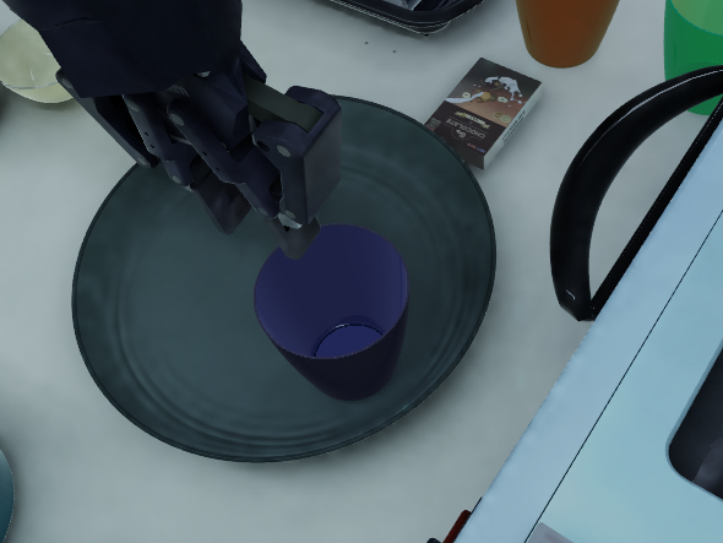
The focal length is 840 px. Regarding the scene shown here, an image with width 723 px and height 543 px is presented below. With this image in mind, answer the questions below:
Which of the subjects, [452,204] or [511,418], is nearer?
[511,418]

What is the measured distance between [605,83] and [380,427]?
0.302m

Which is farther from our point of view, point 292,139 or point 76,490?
point 76,490

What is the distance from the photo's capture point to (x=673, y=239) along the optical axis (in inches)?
10.77

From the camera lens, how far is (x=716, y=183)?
283 millimetres

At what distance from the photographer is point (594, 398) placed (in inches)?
9.79

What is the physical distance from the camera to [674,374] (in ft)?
0.819

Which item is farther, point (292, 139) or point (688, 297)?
point (292, 139)

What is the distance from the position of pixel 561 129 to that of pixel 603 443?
0.355 m

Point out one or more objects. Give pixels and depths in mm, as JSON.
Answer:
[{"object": "blue cup", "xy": [355, 277], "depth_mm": 465}, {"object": "small brown food box", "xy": [480, 109], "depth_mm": 554}]

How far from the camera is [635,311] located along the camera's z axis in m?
0.262

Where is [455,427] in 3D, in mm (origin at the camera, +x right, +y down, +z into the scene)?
(52, 86, 461)

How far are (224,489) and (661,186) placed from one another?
322 millimetres

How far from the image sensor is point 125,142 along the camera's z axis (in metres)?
0.378

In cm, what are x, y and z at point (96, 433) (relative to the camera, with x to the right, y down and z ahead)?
(-15.4, 9.4, 48.5)

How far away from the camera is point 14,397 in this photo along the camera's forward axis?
50.4 centimetres

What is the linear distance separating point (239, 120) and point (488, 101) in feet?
0.936

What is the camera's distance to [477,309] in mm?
464
